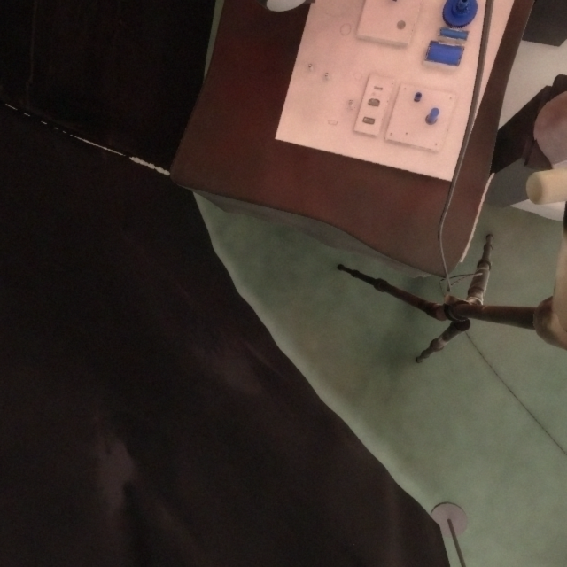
**camera to the large blue cylinder near (451, 57) distance pls
Tell me briefly.**
About 74.1 centimeters.

**Which is nearer in depth, the light stand near (457, 312) or the large blue gear near (451, 11)? Answer in a sentence.**
It's the light stand.

**Give me the range from the camera to the spot at pixel (497, 421). Answer in a sentence.**
It's about 150.0 centimeters away.

**For this image, determine the depth of the spot at pixel (389, 41). Tell me briefly.**
77.9 centimeters.

